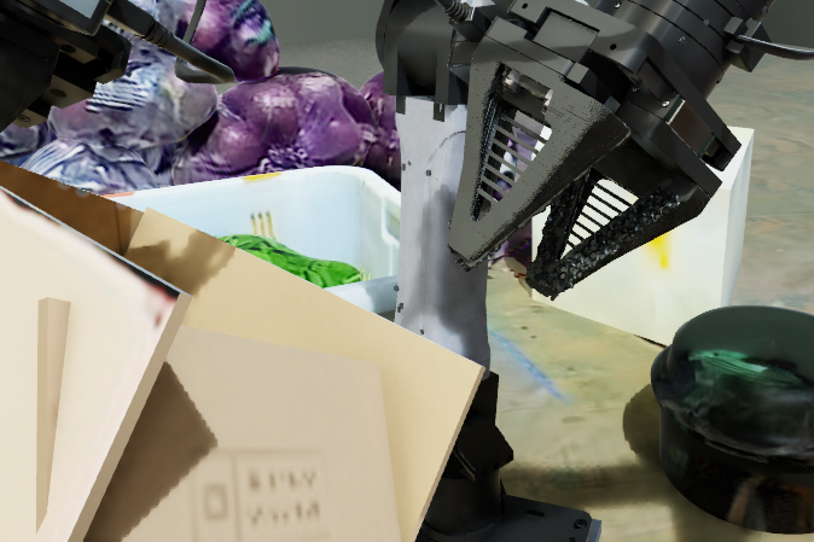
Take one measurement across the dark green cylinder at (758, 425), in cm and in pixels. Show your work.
True span ≈ 29.2 cm
Endpoints: (733, 523), (789, 309)
Span in the image = √((789 - 733)² + (523 - 309)²) = 221 px
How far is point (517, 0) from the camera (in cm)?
28.4
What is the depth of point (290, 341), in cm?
33.2
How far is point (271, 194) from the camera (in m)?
1.090
